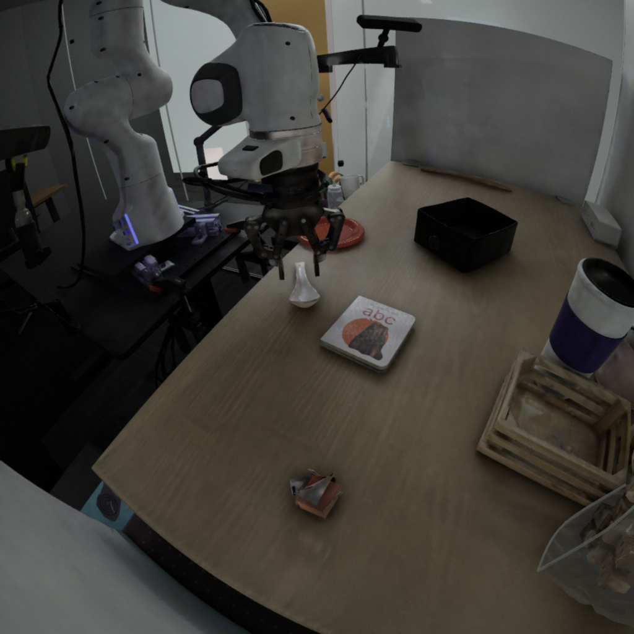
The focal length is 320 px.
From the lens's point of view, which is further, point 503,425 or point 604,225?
point 604,225

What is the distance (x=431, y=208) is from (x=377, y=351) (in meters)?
0.34

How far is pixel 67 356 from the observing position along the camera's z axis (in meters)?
1.49

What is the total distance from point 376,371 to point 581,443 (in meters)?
0.27

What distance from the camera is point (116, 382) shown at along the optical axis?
1354mm

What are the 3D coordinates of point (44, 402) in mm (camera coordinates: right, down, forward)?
(-1483, 466, 1243)

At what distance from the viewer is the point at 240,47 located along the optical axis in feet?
0.83

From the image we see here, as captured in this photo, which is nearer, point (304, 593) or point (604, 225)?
point (304, 593)

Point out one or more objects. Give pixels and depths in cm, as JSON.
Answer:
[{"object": "white spoon", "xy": [308, 293], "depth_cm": 47.8}, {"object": "alphabet booklet", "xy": [374, 328], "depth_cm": 40.3}, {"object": "black box", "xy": [480, 232], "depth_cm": 59.6}, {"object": "light wooden crate", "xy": [530, 419], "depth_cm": 29.1}, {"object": "small red block", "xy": [321, 491], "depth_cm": 23.9}, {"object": "white power strip box", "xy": [602, 219], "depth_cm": 57.3}]

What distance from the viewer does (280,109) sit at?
0.948 ft

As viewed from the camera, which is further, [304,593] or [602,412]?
[602,412]

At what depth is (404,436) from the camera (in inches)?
11.94

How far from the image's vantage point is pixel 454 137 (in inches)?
34.60

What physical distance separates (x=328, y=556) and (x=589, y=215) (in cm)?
99.9

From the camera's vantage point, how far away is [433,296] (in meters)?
0.46

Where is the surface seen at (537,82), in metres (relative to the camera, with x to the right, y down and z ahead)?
(0.686, -0.728, 0.629)

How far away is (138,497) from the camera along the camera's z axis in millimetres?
258

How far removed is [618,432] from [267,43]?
1.815 ft
